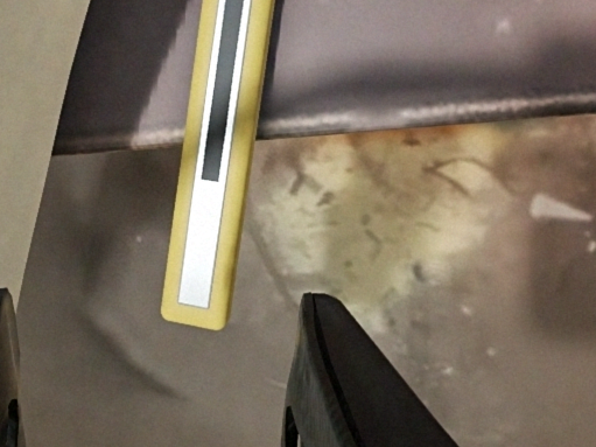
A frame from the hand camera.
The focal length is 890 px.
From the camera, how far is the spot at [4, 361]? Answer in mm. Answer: 88 mm
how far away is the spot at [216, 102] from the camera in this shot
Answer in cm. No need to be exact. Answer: 16 cm
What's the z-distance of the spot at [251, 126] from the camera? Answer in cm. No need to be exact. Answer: 16 cm
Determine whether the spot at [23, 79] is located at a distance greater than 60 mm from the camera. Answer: Yes
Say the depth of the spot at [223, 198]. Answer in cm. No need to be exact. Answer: 16 cm
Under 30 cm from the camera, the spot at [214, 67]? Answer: Yes
